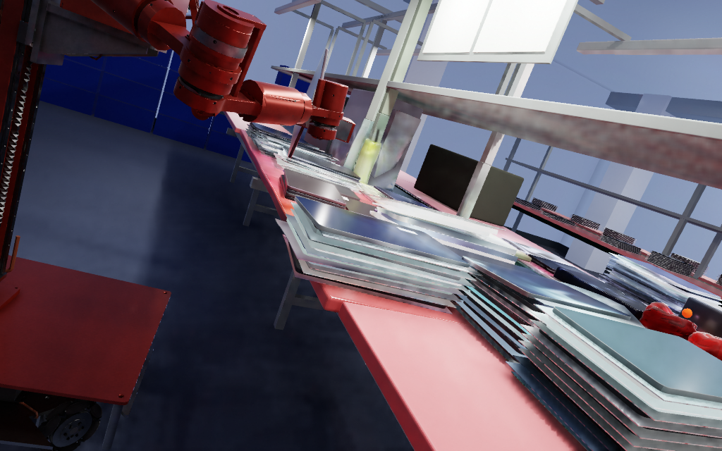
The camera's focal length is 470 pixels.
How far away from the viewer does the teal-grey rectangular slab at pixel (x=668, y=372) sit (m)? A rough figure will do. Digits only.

0.51

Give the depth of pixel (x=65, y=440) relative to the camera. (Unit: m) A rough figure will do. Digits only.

1.10

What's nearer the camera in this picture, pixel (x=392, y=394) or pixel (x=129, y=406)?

pixel (x=392, y=394)

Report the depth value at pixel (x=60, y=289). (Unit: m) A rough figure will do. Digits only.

1.31

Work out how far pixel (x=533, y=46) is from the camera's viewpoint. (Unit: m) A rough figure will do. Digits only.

1.07

